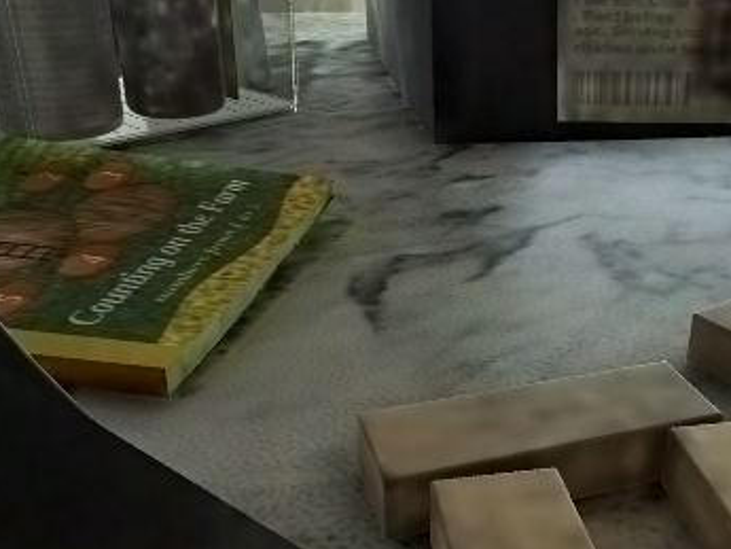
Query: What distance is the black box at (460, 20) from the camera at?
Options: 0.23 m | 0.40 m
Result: 0.40 m
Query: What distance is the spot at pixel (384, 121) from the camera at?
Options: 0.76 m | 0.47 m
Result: 0.47 m
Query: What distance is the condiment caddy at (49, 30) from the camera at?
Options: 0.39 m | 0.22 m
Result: 0.39 m
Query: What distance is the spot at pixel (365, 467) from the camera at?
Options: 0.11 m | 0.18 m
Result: 0.18 m
